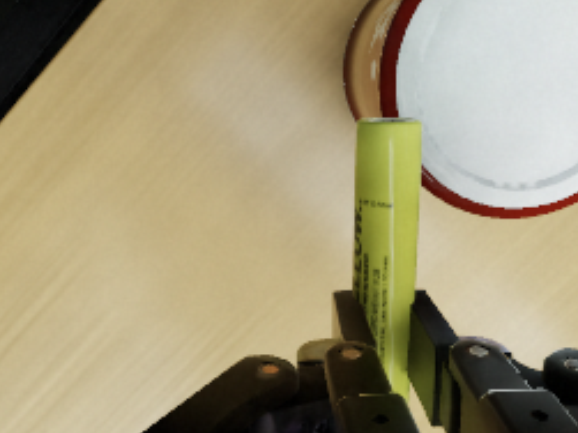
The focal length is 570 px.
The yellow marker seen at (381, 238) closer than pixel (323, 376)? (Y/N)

N

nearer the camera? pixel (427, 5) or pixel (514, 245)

pixel (427, 5)

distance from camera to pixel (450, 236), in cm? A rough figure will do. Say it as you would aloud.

twenty-nine centimetres

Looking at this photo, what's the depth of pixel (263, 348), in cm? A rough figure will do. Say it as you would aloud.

thirty centimetres

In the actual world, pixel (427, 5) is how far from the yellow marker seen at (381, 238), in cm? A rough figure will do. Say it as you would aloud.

seven centimetres

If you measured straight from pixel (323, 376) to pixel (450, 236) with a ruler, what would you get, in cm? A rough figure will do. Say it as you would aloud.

eighteen centimetres

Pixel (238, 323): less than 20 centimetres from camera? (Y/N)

N

